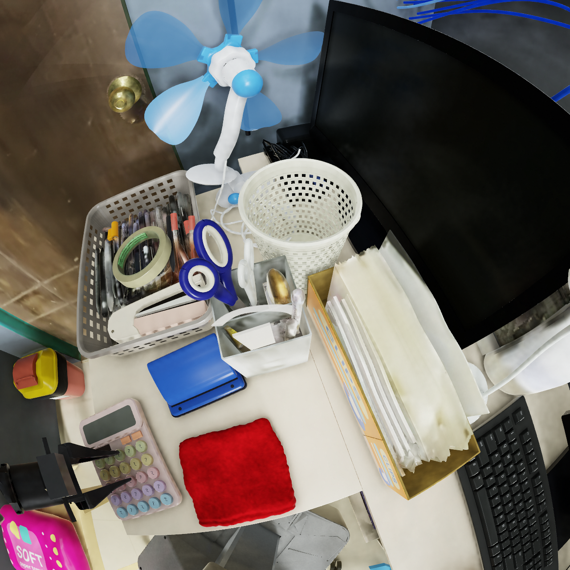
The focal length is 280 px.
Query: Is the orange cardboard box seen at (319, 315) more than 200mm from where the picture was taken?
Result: Yes.
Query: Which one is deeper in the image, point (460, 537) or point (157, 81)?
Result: point (157, 81)
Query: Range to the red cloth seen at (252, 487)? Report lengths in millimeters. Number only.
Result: 276
